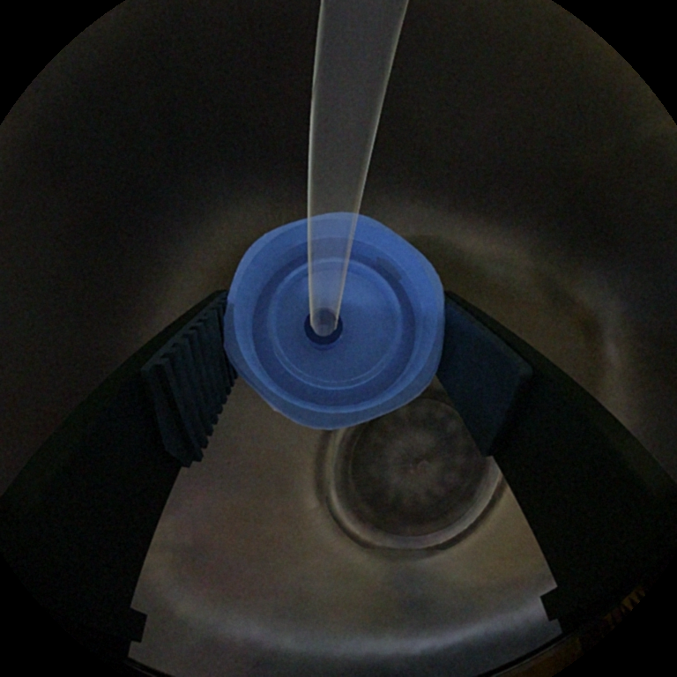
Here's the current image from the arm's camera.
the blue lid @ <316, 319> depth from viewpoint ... 0.068m
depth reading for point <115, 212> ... 0.075m
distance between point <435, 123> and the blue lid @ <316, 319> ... 0.094m
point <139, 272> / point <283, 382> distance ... 0.084m
